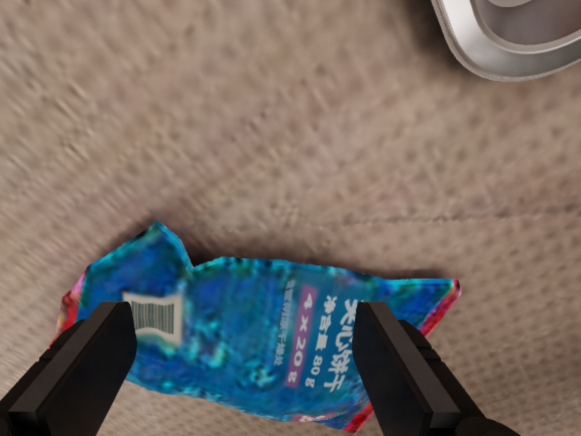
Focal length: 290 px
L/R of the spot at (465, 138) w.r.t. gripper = right
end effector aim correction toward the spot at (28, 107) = left 0.08 m and up 0.06 m
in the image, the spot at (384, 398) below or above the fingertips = below
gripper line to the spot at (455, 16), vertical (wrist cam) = up 0.09 m
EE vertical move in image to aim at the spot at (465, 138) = up
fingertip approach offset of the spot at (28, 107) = 0.04 m
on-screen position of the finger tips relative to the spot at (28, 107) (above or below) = below
